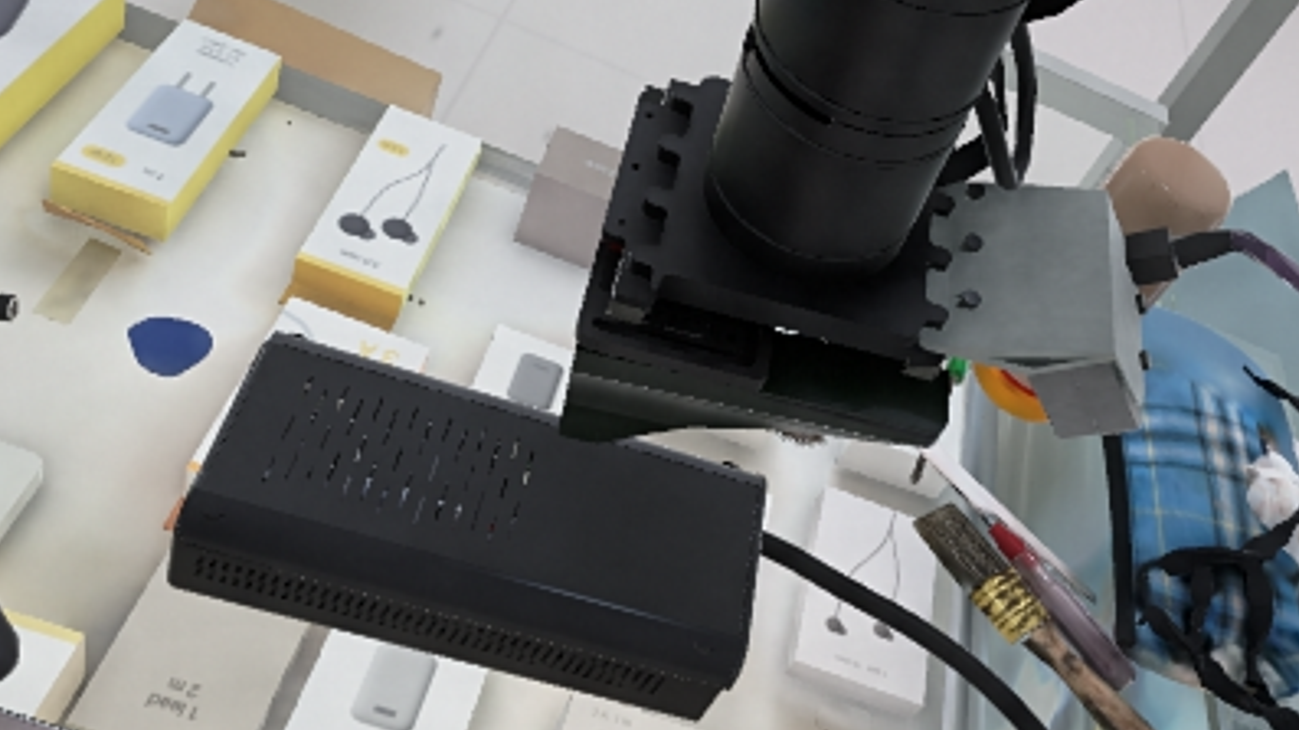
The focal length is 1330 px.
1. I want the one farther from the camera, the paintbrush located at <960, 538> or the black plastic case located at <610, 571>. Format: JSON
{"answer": "paintbrush"}
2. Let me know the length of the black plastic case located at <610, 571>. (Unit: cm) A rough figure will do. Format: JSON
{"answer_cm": 18}
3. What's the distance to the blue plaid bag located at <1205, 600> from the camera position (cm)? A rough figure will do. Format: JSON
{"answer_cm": 54}
